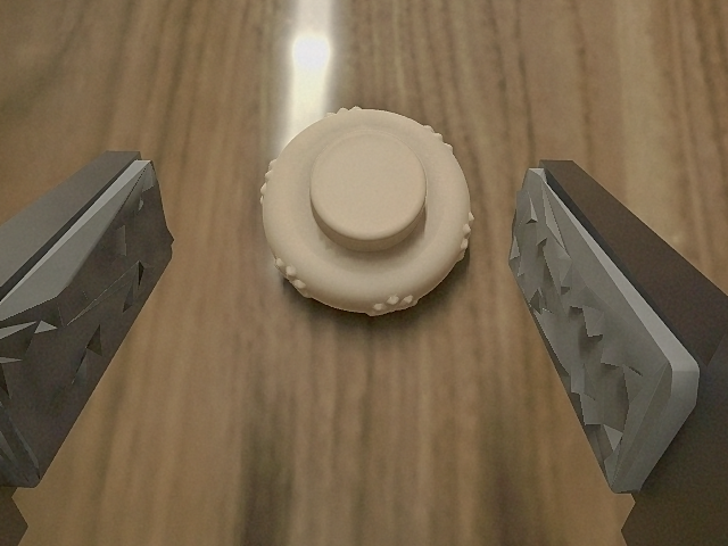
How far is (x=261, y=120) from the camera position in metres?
0.14

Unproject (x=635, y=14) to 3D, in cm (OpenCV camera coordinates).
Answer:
(8.0, -7.6, 15.2)

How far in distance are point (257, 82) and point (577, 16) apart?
0.10 meters

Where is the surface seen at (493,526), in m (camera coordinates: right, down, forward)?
(0.031, 0.060, 0.123)

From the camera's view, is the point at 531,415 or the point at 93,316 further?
the point at 531,415

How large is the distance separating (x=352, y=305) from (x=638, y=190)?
8.6cm

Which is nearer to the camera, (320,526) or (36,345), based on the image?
(36,345)

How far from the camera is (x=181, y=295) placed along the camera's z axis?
0.436 ft

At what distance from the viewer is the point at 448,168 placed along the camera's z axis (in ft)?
0.40

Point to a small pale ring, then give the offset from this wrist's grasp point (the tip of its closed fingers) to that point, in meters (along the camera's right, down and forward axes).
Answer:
(332, 236), offset (-0.004, 0.000, 0.042)

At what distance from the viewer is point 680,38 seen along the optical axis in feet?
0.49

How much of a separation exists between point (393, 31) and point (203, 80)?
5.6 centimetres

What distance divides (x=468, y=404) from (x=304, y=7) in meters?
0.12

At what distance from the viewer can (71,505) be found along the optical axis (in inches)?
4.81

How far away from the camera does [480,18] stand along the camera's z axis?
5.93 inches

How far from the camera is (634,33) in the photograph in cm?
15.0

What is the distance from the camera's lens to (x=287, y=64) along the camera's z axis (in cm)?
14.7

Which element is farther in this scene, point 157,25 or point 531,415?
point 157,25
